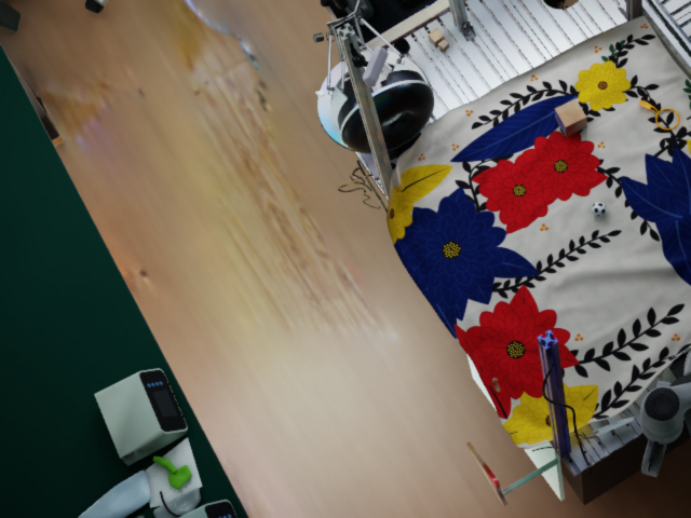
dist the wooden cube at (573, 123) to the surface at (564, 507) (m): 1.12
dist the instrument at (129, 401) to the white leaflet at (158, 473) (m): 0.19
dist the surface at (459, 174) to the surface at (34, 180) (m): 1.10
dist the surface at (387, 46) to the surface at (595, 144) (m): 0.61
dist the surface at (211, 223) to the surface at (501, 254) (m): 1.25
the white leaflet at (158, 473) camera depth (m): 4.37
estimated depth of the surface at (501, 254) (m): 4.45
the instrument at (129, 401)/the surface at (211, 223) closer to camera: instrument at (129, 401)
